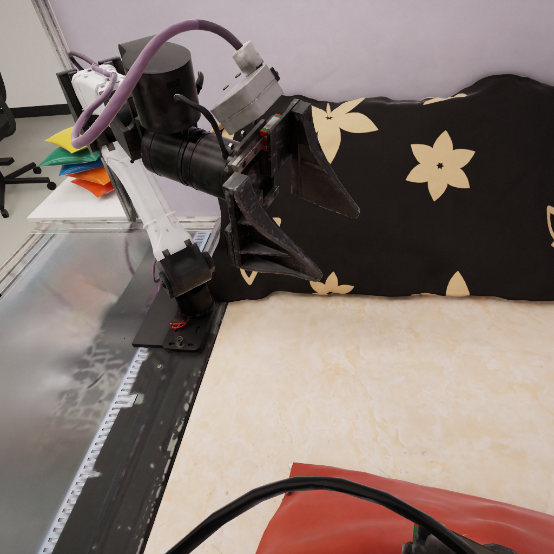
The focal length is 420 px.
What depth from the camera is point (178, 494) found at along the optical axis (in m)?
0.552

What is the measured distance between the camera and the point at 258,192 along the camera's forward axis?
386 millimetres

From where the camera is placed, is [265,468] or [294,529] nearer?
[294,529]

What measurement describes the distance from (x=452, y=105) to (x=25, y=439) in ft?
2.816

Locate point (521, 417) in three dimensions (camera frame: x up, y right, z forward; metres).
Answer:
(-0.193, 0.334, 0.569)

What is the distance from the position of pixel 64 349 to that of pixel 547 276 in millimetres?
851

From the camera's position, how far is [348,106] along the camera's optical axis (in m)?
0.727

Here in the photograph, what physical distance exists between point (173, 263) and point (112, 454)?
0.968 ft

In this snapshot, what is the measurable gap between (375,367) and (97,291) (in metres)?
0.591

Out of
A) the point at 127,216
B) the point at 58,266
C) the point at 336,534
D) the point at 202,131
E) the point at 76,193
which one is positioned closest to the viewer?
the point at 336,534

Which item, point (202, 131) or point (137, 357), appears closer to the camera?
point (202, 131)

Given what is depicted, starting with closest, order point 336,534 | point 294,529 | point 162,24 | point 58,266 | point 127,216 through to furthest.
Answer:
1. point 336,534
2. point 294,529
3. point 162,24
4. point 58,266
5. point 127,216

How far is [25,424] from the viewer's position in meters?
0.660

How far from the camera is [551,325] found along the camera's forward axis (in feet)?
2.206

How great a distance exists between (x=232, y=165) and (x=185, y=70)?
0.287ft

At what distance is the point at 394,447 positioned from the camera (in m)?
0.561

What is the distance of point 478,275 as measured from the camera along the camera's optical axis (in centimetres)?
70.7

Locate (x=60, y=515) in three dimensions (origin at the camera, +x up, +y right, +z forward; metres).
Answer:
(-0.316, -0.286, 0.551)

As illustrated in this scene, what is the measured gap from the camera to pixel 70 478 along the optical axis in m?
0.587

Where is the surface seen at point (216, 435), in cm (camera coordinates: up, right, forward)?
(-23.2, -8.8, 60.6)

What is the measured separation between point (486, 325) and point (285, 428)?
373 mm

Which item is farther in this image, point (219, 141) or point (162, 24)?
point (162, 24)

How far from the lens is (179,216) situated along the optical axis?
105.0 cm
